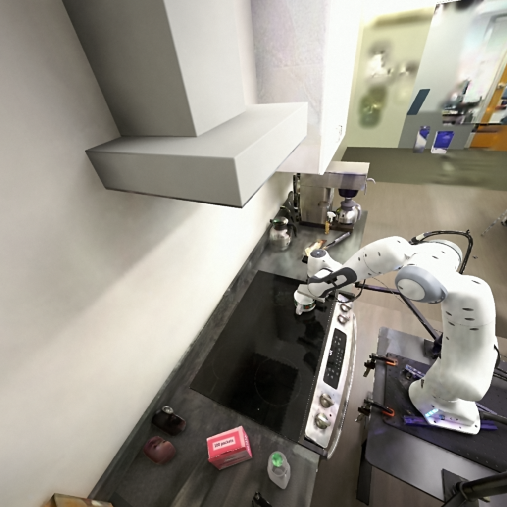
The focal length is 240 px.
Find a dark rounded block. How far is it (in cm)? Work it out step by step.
Pixel: (170, 424)
Endpoints: (156, 411), (180, 433)
Span in the image = sqrt((180 - 156)^2 + (433 - 411)^2) = 33 px
Real span ≈ 12.5 cm
Distance = focal length * real span / span in the image = 240 * 12.5 / 33 = 90.9 cm
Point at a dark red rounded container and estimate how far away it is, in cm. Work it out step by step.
Pixel: (155, 446)
Endpoints: (148, 441), (170, 459)
Span in the image = sqrt((170 - 148)^2 + (459 - 441)^2) = 28 px
Real span ≈ 10.6 cm
Distance = focal length * real span / span in the image = 240 * 10.6 / 28 = 90.9 cm
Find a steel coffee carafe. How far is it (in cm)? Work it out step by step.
Pixel: (284, 236)
Endpoints: (283, 216), (283, 246)
Span in the image = 246 - 216 = 30 px
Real span ≈ 21.8 cm
Distance = focal length * real span / span in the image = 240 * 21.8 / 30 = 174.4 cm
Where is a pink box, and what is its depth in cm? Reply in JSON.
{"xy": [236, 446], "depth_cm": 78.1}
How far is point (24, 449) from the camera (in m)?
0.573
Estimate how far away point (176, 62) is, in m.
0.459
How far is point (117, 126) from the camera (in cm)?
62.7
